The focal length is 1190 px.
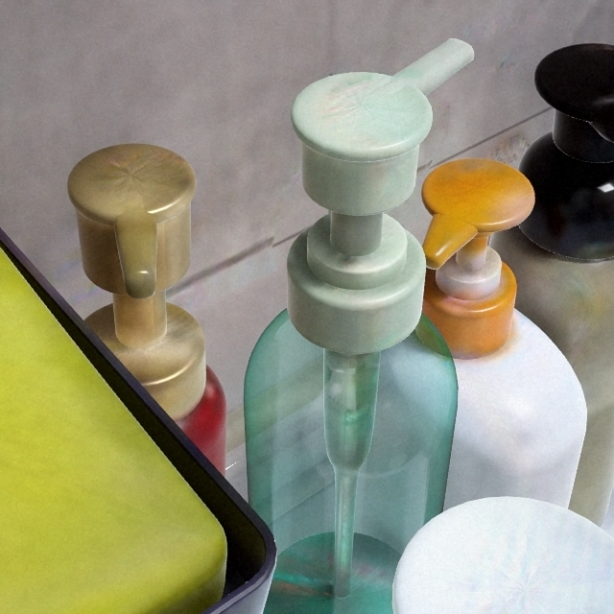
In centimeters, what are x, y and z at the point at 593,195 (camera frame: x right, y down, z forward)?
(9.1, -3.6, 37.8)

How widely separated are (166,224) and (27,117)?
0.349 ft

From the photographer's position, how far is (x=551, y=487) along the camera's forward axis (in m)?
0.38

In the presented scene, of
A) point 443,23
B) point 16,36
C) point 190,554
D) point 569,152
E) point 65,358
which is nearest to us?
point 190,554

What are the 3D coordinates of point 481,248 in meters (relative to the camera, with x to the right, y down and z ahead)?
(0.053, -0.018, 0.360)

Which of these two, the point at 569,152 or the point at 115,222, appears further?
the point at 569,152

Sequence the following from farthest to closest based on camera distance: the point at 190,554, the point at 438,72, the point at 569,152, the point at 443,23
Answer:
the point at 443,23 > the point at 569,152 > the point at 438,72 > the point at 190,554

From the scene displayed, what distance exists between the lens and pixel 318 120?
267 mm

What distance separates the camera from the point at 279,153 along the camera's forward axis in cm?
42.8

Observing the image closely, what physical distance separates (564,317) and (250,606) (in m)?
0.22

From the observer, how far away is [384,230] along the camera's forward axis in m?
0.30

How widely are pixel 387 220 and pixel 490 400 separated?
90 millimetres

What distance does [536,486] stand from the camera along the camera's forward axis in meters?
0.38

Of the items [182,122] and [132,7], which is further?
[182,122]

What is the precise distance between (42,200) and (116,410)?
0.17 m

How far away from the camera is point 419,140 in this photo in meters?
0.26

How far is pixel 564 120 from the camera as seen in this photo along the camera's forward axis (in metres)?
0.38

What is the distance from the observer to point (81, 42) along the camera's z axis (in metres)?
0.35

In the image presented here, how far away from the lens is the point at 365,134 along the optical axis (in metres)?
0.26

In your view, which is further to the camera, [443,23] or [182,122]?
[443,23]

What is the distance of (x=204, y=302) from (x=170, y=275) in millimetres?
170

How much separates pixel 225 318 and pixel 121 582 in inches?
10.54

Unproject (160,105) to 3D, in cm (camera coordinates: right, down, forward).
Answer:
(-4.7, -6.4, 38.0)
